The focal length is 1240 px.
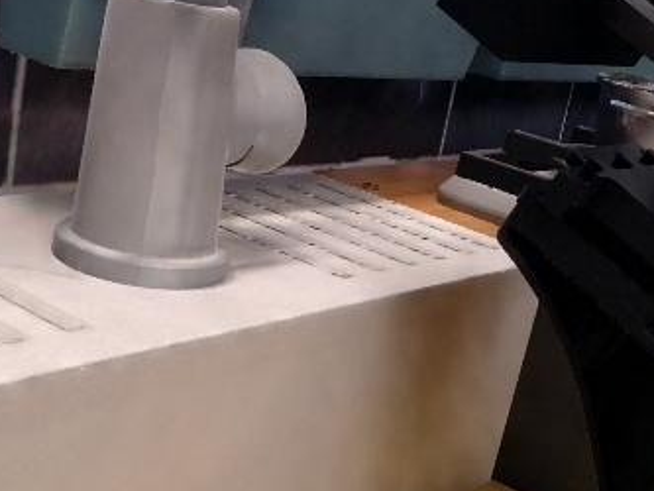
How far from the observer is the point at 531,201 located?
1.071ft

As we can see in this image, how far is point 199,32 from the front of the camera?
1.053ft

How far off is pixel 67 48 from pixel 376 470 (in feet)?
0.536

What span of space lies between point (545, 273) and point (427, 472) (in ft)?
0.402

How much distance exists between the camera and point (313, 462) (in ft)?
1.200

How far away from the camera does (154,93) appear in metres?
0.322

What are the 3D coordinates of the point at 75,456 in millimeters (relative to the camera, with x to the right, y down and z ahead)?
(-57, 48, 281)

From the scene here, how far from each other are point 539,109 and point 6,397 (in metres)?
0.456

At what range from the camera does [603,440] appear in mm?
337

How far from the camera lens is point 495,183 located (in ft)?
1.625

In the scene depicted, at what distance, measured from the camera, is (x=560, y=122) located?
0.689 m

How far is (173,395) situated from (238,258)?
8.0cm

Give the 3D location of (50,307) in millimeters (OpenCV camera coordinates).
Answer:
(-67, 15, 300)

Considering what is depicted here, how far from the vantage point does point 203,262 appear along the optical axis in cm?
34.0

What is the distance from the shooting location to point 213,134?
1.092 ft

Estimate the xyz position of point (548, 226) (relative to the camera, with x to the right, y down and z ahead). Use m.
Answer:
(0.058, -0.005, 0.324)
